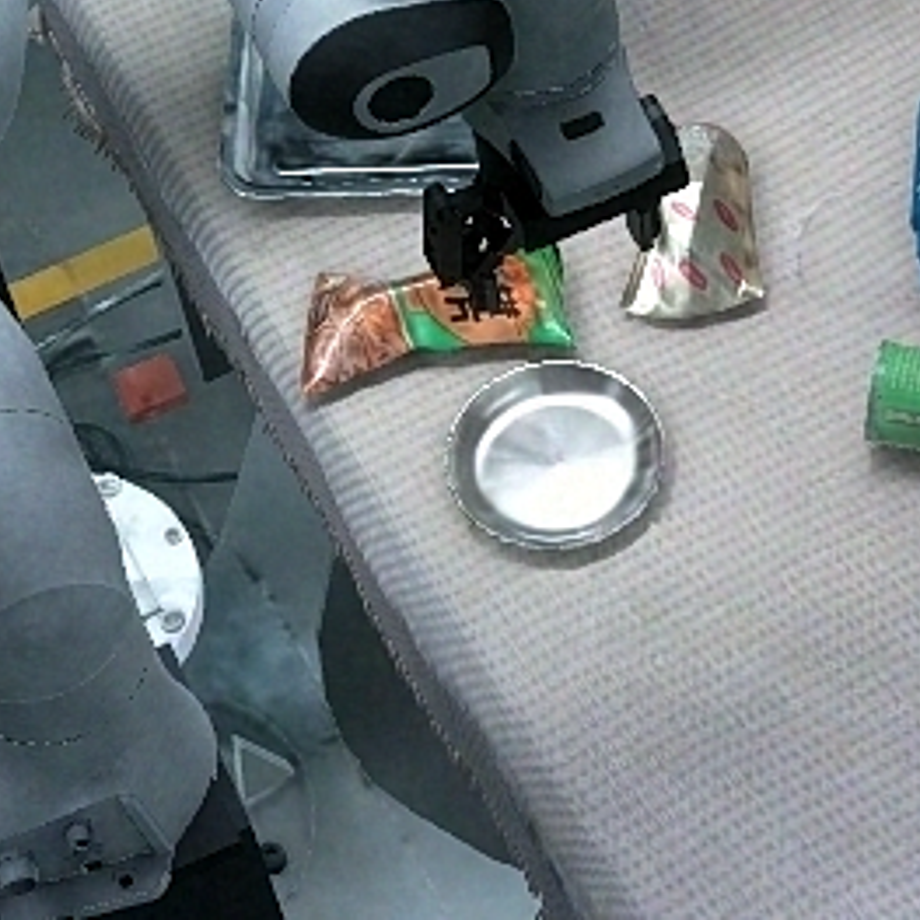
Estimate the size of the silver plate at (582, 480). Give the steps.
Actual span ≈ 13.9 cm
Edge pixels: (445, 454), (663, 454)
Span in the image = 663 − 445 = 218 px
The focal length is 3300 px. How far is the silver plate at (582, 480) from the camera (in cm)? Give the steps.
Distance = focal length × actual span / span in the image = 3300 × 13.9 / 218 = 210.4 cm
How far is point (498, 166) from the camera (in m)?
1.693
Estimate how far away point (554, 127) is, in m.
1.629
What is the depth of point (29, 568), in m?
1.627
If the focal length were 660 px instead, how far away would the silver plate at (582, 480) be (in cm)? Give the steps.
Distance = focal length × actual span / span in the image = 660 × 13.9 / 218 = 42.1 cm
